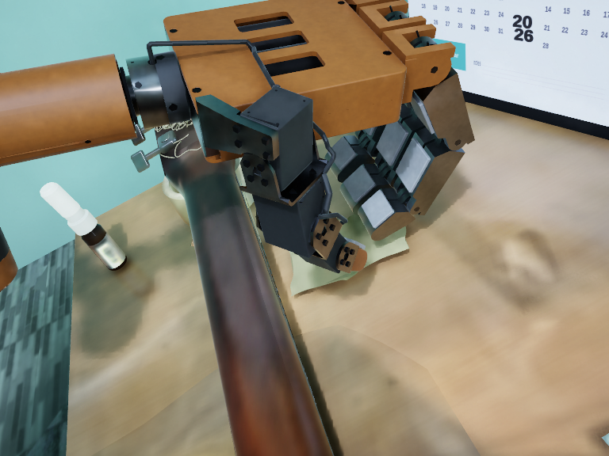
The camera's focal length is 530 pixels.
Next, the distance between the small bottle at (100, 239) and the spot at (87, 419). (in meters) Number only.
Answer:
0.183
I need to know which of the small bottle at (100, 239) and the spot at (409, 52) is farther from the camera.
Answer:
small bottle at (100, 239)
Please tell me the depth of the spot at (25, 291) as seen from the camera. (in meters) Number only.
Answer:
1.884
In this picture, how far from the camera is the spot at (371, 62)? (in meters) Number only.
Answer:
0.309
